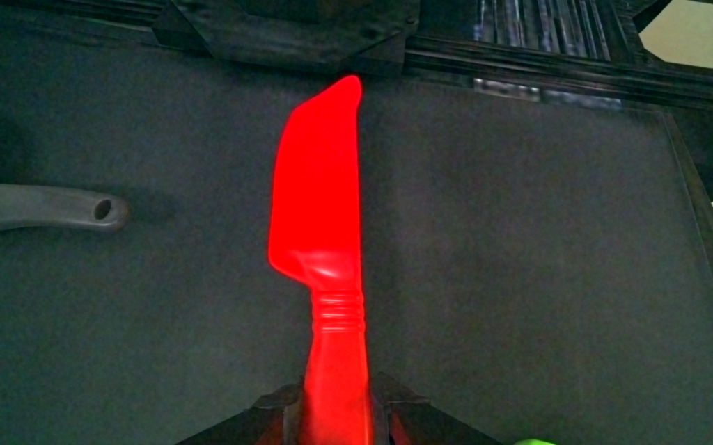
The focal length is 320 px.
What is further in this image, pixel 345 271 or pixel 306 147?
pixel 306 147

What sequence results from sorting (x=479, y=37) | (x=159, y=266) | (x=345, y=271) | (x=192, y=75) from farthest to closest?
(x=479, y=37) > (x=192, y=75) > (x=159, y=266) > (x=345, y=271)

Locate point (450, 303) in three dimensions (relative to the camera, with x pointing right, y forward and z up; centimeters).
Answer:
(5.6, 19.0, -4.8)

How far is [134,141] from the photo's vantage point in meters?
0.223

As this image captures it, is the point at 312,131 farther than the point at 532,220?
No

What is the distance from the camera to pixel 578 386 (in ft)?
0.574

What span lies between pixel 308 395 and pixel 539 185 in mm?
211

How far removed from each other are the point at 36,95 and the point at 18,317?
0.545 ft

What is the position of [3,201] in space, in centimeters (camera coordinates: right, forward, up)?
(-18.0, 16.3, 1.1)

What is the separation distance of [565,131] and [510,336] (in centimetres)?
17.5

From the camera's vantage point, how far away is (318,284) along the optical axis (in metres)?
0.126

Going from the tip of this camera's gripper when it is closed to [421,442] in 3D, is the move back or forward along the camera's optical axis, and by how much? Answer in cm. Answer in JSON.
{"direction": "back", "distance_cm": 5.5}

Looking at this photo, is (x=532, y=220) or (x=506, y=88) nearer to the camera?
(x=532, y=220)

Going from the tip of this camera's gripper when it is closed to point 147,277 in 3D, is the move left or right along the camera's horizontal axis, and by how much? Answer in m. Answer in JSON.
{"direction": "left", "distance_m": 0.113}

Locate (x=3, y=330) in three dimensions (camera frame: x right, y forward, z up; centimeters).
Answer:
(-18.5, 16.7, -5.7)

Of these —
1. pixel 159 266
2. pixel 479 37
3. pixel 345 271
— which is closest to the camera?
pixel 345 271

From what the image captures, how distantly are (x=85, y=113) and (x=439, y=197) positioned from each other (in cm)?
25.9

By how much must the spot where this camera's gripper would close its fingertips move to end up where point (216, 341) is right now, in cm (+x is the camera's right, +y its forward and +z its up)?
(-6.8, 4.9, -0.3)

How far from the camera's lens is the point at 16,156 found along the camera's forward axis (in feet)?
0.693

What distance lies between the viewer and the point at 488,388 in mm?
171

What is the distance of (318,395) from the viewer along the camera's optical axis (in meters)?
0.108

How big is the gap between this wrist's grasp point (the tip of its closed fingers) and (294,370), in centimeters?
5.5

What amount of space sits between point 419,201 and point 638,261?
14.8 centimetres

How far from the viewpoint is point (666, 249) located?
0.708ft

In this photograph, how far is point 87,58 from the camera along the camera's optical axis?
9.95 inches

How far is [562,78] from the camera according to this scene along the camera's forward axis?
27.3cm

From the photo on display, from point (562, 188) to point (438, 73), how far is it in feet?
0.452
